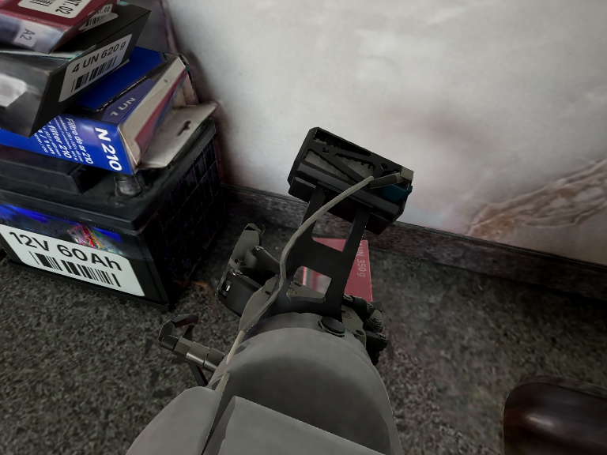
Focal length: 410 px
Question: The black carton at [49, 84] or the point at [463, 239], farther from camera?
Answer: The point at [463, 239]

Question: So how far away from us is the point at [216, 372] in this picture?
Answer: 7 in

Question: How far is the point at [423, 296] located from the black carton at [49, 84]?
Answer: 16 in

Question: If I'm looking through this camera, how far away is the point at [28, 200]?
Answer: 15 in

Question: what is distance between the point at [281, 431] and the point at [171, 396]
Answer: 13 in

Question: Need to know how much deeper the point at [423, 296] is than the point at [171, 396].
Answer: 3 in

